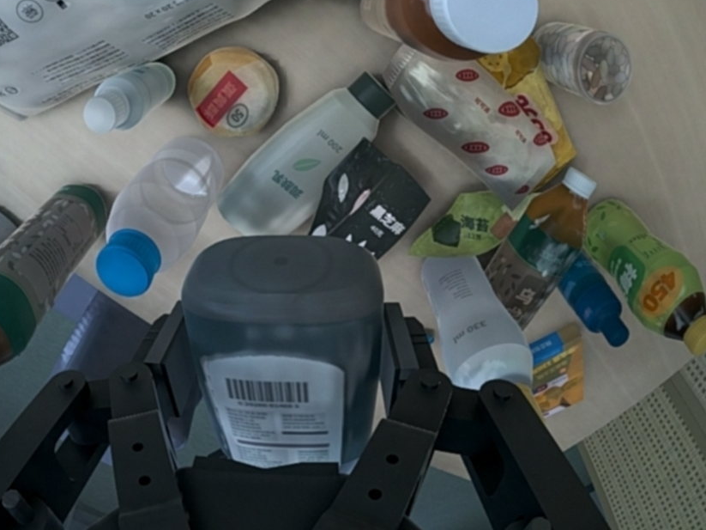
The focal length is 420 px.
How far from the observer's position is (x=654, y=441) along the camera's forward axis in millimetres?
853

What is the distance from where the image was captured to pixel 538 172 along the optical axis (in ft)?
1.04

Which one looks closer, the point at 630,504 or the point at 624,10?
the point at 624,10

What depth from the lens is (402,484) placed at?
0.07 metres

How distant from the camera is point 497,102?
0.27 meters

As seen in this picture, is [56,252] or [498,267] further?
[498,267]

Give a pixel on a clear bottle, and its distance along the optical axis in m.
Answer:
[191,172], 0.262 m

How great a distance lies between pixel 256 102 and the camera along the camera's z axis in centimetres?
27.8

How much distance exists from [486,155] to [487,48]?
16.4cm

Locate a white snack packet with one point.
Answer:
(416,82)

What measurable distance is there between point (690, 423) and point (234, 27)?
118.3cm

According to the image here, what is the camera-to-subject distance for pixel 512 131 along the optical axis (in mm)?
278

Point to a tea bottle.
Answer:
[42,246]

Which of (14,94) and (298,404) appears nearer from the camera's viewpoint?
(298,404)

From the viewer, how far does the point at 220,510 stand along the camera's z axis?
0.219 ft

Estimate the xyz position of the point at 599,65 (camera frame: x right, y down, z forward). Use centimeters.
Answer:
(17.1, -13.2, 22.7)

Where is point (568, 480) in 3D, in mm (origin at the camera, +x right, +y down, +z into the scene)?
(46, 46, 72)

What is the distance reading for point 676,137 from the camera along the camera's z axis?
0.34m

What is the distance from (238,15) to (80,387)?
22.9 cm
